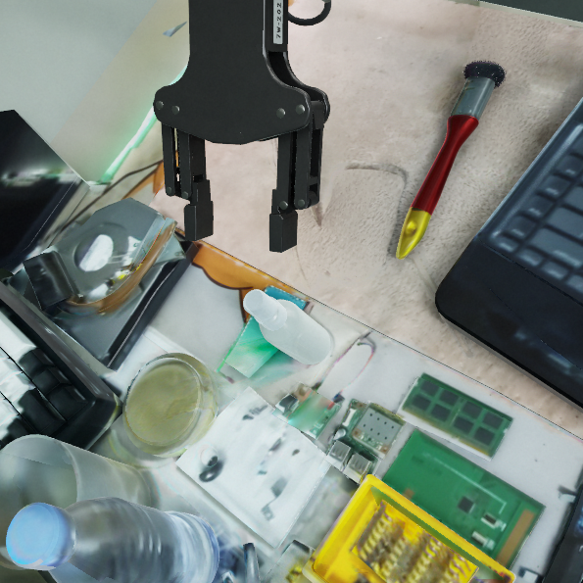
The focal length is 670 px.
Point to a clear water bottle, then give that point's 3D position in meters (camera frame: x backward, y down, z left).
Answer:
[136,563], at (-0.376, 0.154, 0.087)

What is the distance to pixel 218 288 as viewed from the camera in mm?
574

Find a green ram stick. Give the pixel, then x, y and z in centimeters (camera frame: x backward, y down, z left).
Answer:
(462, 429), at (-45.4, 9.3, -11.5)

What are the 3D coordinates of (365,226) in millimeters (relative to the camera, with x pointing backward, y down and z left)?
(-541, -52, -60)

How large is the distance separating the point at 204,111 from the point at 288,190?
58 millimetres

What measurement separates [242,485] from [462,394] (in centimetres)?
17.2

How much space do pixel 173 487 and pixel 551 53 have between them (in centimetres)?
45.5

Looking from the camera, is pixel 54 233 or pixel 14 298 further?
pixel 54 233

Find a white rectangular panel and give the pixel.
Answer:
(236, 469)

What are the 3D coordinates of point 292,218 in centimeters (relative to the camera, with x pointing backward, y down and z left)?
(-34.4, -3.8, 0.0)

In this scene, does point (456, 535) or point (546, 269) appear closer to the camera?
point (456, 535)

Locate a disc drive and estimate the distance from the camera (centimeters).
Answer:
(105, 289), 59.6 centimeters

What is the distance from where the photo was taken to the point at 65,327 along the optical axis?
0.596 metres

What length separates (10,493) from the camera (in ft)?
1.589

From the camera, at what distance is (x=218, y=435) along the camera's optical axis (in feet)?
1.689

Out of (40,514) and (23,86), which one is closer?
(40,514)

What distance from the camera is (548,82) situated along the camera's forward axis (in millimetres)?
530

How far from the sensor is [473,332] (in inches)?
17.85

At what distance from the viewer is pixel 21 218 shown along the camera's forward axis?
0.667m

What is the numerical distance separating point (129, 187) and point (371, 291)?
283mm

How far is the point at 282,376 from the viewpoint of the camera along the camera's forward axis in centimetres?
52.0
